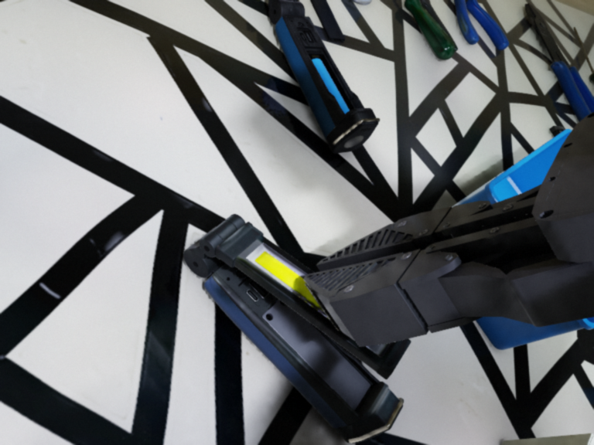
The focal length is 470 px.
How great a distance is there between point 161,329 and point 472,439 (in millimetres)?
244

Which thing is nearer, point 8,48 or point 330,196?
point 8,48

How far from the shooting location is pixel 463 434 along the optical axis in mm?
351

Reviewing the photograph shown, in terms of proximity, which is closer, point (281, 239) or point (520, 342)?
point (281, 239)

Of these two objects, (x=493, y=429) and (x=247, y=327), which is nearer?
(x=247, y=327)

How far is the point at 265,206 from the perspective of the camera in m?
0.356

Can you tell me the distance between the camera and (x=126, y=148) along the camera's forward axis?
12.70 inches

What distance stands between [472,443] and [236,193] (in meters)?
0.256

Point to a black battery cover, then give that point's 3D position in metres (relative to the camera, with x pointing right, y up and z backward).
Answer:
[324, 18], at (0.029, 0.215, -0.496)

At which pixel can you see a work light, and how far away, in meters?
(300, 34), 0.429 meters

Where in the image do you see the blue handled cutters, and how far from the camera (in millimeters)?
[503,42], 656 millimeters

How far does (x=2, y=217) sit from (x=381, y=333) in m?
0.220

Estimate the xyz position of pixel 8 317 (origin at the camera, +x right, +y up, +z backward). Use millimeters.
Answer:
(-151, -50, -247)

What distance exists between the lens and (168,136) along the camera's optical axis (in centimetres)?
34.3

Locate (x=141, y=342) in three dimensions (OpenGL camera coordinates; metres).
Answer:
(-0.090, -0.069, -0.272)

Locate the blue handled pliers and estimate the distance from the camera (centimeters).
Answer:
(581, 103), 68.1 centimeters

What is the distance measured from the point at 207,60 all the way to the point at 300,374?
26.4 centimetres

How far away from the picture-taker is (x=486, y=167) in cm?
52.2

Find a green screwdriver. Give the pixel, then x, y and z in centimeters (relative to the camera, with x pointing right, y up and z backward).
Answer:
(442, 45), at (17.2, 21.0, -55.9)

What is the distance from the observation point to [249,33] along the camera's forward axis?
17.08 inches

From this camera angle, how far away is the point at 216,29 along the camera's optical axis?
1.364 ft

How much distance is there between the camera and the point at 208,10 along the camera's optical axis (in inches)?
16.59
